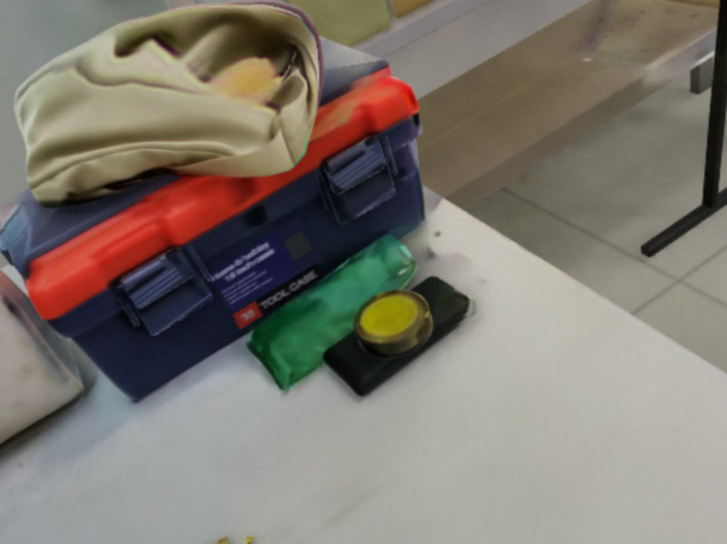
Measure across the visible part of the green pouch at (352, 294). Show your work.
Actual span ≈ 18.8 cm
Edge pixels: (264, 365), (408, 250)
Apparent span = √((408 − 264)² + (365 − 250)²) = 184 px
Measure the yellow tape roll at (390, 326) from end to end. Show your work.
Actual span ≈ 7.0 cm
Edge pixels: (355, 336), (430, 312)
Apparent span = √((430 − 355)² + (336 − 312)²) = 79 px
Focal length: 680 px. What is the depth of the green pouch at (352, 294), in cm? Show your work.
Distance from the camera = focal length × actual span ÷ apparent span = 680 × 18.8 ÷ 184 = 69.5 cm
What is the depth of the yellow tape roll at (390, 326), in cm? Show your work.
Distance from the camera = focal length × actual span ÷ apparent span = 680 × 7.0 ÷ 79 = 60.3 cm
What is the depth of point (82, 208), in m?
0.612
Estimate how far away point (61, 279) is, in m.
0.571
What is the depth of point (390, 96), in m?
0.647
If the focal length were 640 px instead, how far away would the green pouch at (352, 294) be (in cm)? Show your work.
Distance from the camera = focal length × actual span ÷ apparent span = 640 × 18.8 ÷ 184 = 65.4 cm
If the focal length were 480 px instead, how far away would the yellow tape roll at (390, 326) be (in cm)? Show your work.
Distance from the camera = focal length × actual span ÷ apparent span = 480 × 7.0 ÷ 79 = 42.5 cm
